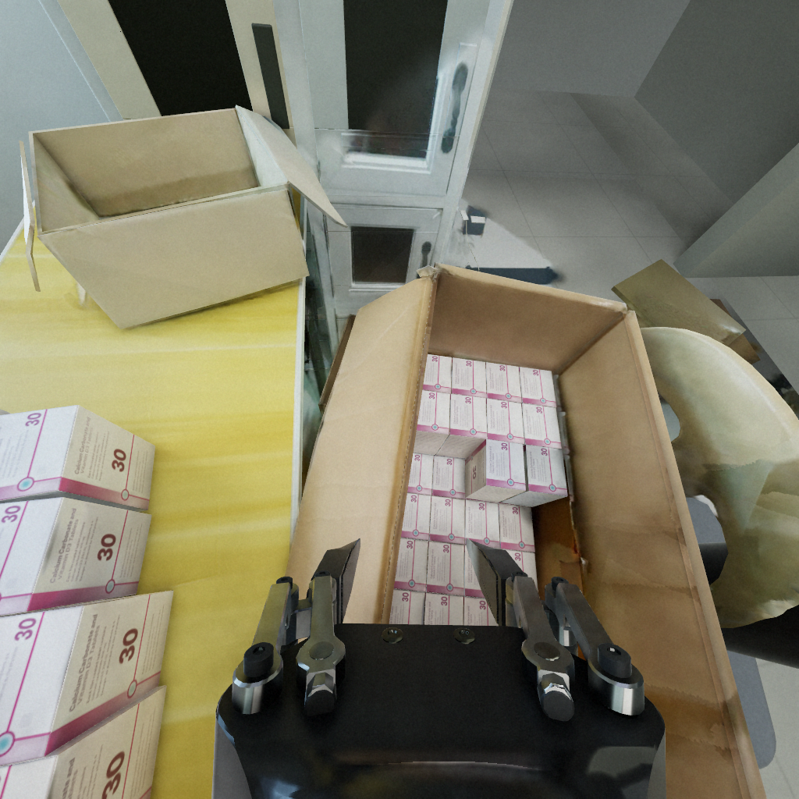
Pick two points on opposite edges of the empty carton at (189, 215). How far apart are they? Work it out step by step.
Physical size ≈ 24.7 cm
Edge pixels: (177, 114), (201, 307)
Size in the image = √((201 - 177)² + (307 - 114)²) = 194 px
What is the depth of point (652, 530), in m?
0.276
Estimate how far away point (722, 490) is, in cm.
34.1
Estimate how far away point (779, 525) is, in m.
0.297
